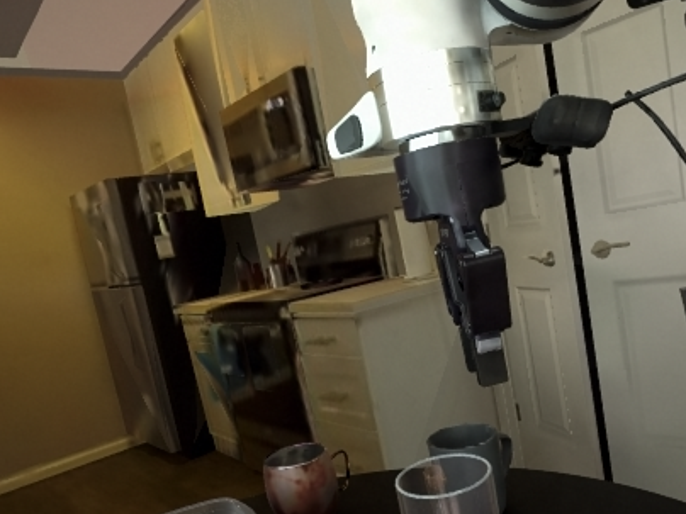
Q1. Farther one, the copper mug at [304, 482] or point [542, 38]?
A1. copper mug at [304, 482]

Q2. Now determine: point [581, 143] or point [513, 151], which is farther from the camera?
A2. point [513, 151]

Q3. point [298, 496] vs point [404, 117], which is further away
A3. point [298, 496]

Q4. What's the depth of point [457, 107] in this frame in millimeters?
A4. 385

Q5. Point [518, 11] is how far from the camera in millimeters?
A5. 373

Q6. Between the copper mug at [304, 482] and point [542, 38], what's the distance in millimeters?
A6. 588

